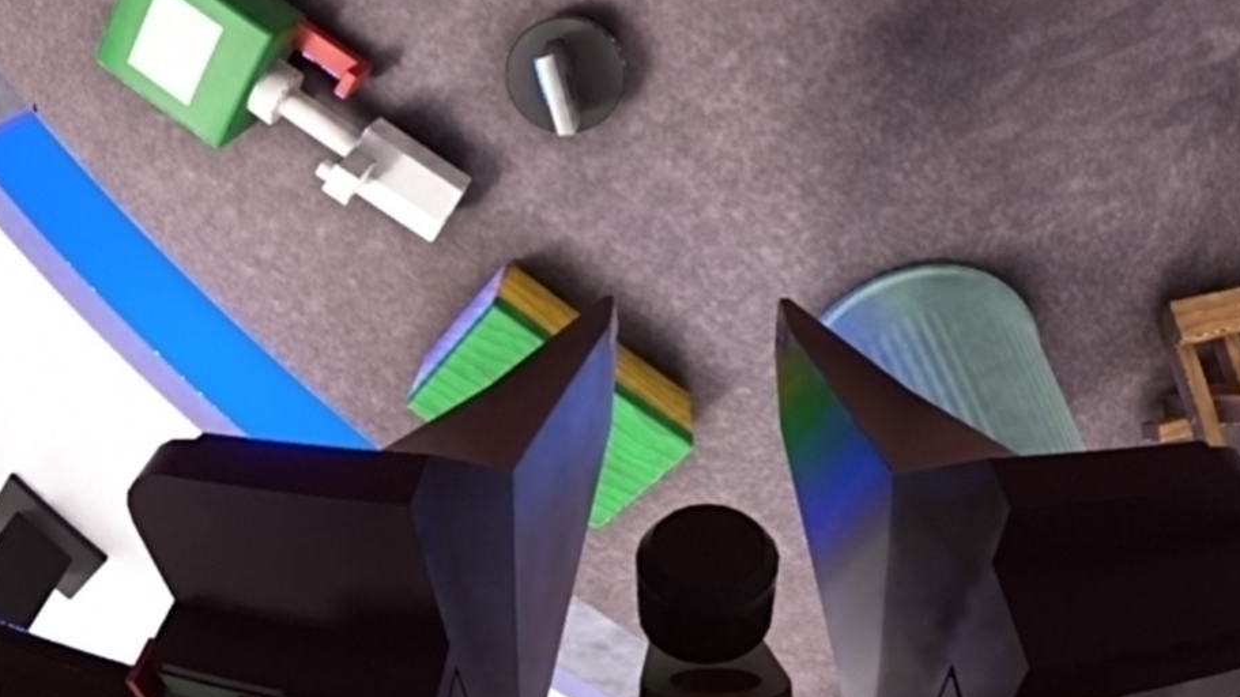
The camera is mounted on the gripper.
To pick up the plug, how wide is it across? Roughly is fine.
3 cm
